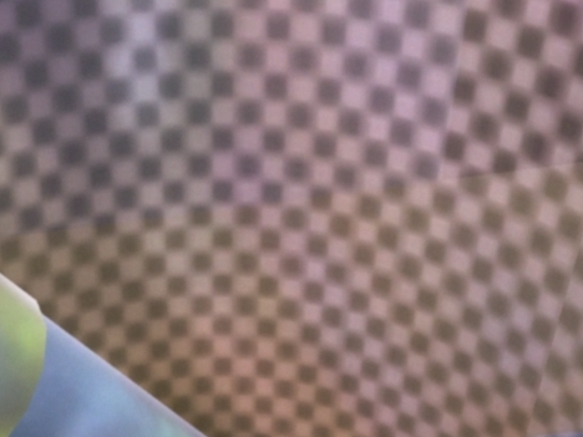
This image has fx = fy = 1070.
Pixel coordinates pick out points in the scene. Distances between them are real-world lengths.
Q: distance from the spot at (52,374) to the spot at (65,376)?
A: 0.001 metres
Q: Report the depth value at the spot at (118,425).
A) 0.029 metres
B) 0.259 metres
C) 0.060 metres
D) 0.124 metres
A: C
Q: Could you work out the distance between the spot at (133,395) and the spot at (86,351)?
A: 0.004 metres
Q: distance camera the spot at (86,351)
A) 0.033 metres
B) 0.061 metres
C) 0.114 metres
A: B
